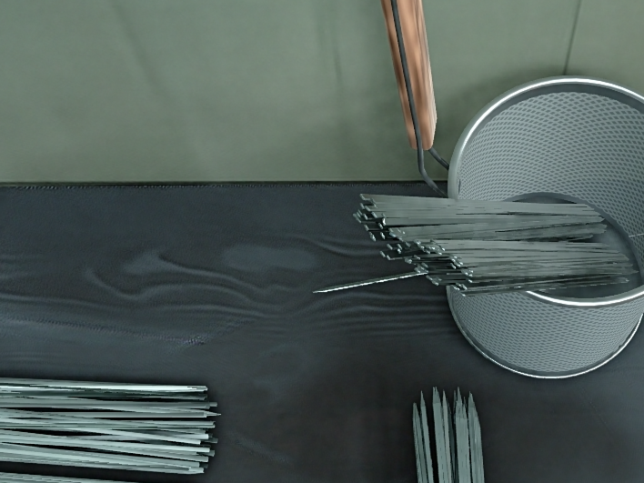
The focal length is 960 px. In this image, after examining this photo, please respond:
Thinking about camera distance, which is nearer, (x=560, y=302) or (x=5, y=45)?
(x=560, y=302)

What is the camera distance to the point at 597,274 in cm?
61.3

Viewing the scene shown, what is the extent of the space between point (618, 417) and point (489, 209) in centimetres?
22.0

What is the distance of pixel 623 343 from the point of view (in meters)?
0.699

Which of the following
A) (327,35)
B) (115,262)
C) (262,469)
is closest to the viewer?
(327,35)

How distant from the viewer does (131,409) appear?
702 millimetres

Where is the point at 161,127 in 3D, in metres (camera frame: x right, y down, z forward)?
(-0.120, -0.085, 0.730)

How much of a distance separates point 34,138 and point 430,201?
376 mm

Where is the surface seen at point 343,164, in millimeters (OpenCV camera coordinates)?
(17, -61, 762)

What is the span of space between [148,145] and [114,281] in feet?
0.360

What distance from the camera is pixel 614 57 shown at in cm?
62.7

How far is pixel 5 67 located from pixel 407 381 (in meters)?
0.358

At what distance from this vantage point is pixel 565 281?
569mm

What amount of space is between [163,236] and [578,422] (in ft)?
1.156

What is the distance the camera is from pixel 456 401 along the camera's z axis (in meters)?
0.663

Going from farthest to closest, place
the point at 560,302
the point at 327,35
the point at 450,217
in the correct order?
the point at 327,35
the point at 560,302
the point at 450,217

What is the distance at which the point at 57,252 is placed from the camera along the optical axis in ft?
2.561

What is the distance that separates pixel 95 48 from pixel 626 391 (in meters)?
0.442

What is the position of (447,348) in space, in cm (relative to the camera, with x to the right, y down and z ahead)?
(9.4, 8.0, 71.4)

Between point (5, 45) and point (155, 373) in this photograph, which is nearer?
point (5, 45)

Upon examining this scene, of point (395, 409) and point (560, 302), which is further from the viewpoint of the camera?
point (395, 409)

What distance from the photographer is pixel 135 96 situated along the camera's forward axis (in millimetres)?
696

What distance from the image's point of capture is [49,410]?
725mm
